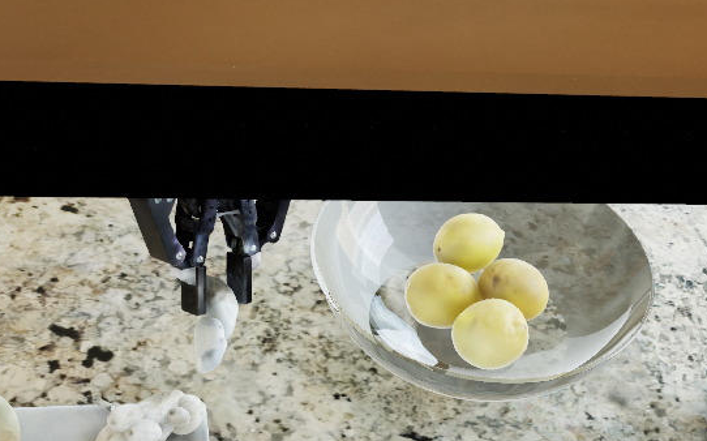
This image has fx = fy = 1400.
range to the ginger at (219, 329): 40.1 inches
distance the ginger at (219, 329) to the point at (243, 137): 17.5 inches
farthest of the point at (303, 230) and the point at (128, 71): the point at (303, 230)
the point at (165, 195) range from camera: 23.9 inches
